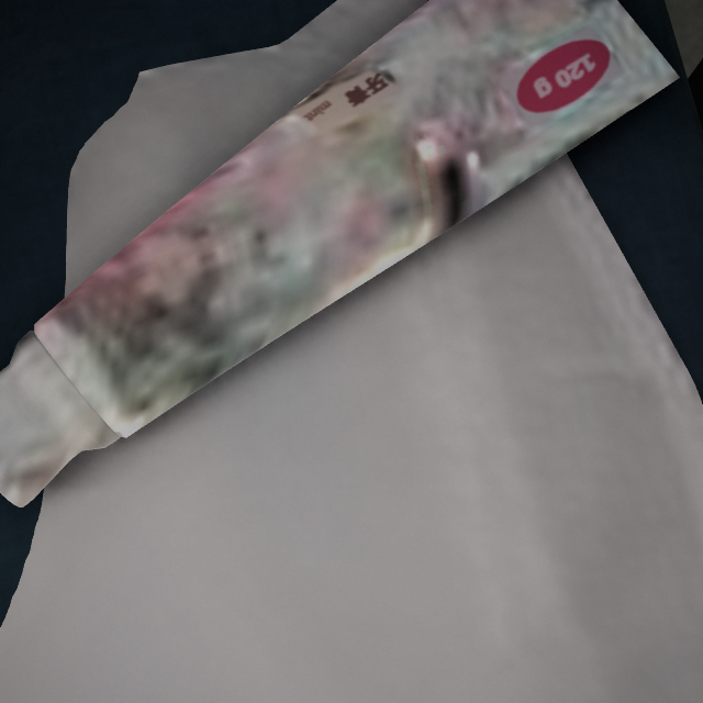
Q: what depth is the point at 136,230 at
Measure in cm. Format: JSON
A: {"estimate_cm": 26.4}
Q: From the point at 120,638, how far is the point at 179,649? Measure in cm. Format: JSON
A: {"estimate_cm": 1.3}
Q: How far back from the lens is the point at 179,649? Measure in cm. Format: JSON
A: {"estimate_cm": 24.5}
